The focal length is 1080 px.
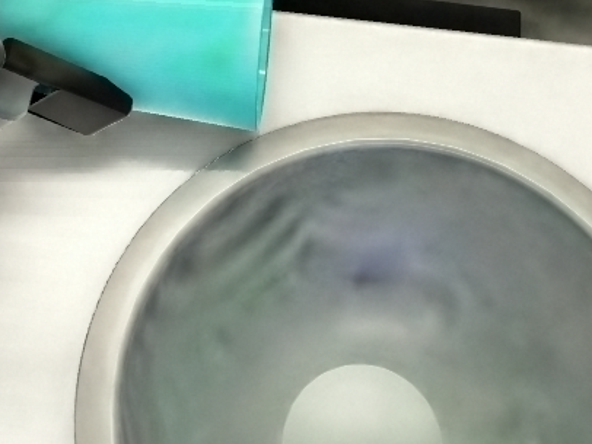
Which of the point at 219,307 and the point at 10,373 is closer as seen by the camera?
the point at 10,373

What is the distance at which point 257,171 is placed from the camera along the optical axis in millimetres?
293

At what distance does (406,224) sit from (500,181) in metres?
0.04

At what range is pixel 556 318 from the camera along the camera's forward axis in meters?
0.32

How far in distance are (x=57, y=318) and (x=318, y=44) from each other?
0.11 meters

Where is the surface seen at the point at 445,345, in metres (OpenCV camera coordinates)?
(0.047, 0.039, 0.342)

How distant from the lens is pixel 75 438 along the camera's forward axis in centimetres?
26.5

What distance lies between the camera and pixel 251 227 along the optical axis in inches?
12.33

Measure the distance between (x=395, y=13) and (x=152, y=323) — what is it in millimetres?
547

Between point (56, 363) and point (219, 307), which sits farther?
point (219, 307)

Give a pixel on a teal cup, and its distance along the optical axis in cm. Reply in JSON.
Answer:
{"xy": [168, 28], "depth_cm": 26.2}

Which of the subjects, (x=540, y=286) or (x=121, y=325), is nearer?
(x=121, y=325)

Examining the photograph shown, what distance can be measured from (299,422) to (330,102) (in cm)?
10.1

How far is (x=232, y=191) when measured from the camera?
0.29 meters

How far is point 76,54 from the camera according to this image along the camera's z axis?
266 millimetres

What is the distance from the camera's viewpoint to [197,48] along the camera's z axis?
26.2 cm

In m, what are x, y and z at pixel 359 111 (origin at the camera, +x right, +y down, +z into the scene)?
(0.018, -0.031, 0.306)

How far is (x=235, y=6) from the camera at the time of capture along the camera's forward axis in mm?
261
